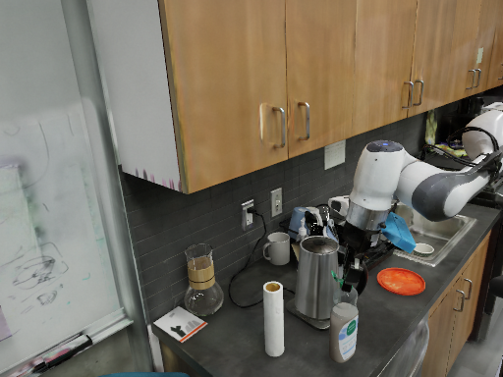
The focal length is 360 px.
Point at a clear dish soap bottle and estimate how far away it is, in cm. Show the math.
Location: (342, 327)
Edge pixels: (330, 316), (357, 317)
Span in pixels = sqrt((357 - 330)**2 + (317 - 316)**2) = 27 px
Physical span ~ 6.7 cm
Distance = focal length * physical span / span in pixels = 360 * 6.7 / 27 = 89.3 cm
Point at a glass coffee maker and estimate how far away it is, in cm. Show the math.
Location: (202, 284)
Edge pixels: (203, 243), (203, 315)
Span in pixels = 315 - 243 = 72 px
Physical span ~ 22.6 cm
Distance = focal length * physical span / span in pixels = 360 * 22.6 / 72 = 113.0 cm
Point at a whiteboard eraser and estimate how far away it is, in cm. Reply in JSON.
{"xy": [76, 348], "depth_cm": 109.3}
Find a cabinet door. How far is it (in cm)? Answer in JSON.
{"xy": [371, 77], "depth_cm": 126.0}
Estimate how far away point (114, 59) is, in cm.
84.6
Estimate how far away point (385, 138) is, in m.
2.113
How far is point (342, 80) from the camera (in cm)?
112.7
